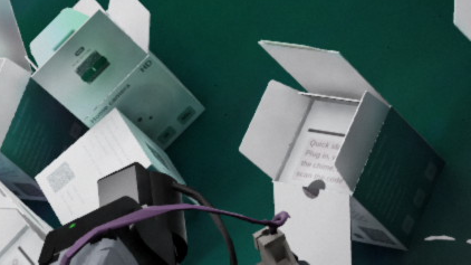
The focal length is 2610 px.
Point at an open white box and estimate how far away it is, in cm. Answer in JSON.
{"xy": [307, 149], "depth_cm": 222.0}
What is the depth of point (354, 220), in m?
2.211
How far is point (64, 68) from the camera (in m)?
2.339
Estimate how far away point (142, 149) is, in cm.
234.2
